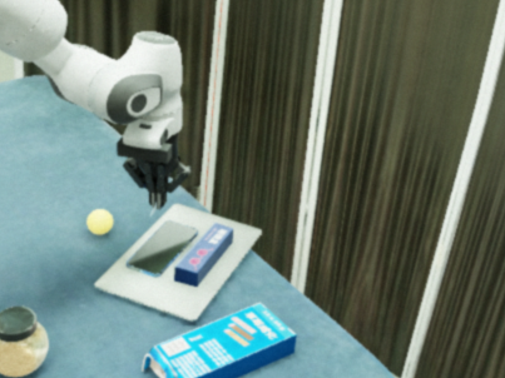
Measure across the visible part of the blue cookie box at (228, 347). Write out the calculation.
Actual size ≈ 22.8 cm
Opposite edges: (159, 377), (284, 323)
Size in pixels = sqrt((284 - 159)^2 + (377 - 323)^2) = 136 px
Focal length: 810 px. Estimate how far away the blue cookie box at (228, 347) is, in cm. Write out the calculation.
Distance = focal length * actual size / size in pixels = 810 * 22.8 / 136 = 135.8 cm
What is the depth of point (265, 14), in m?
2.26
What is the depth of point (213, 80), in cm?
256.6
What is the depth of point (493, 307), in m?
1.60
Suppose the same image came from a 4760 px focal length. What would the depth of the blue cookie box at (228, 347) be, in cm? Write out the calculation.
Distance = focal length * actual size / size in pixels = 4760 * 22.8 / 136 = 798.0 cm
